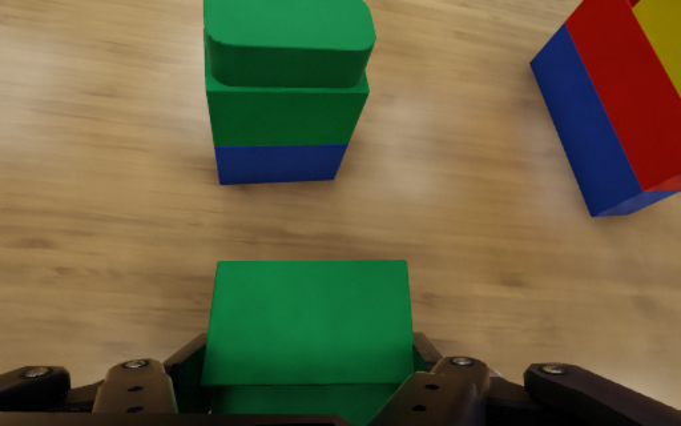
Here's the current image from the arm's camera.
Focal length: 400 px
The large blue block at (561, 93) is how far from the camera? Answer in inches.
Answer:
The camera is 10.8 inches from the large blue block at (561, 93).
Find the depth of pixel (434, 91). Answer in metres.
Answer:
The depth is 0.272 metres.
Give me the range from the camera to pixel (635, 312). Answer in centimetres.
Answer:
Somewhere near 23.6 centimetres.
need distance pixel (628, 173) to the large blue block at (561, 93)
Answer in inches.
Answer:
Somewhere around 2.9 inches.
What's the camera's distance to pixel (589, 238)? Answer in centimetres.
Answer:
Roughly 25.0 centimetres.
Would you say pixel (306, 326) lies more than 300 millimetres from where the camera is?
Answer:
No.
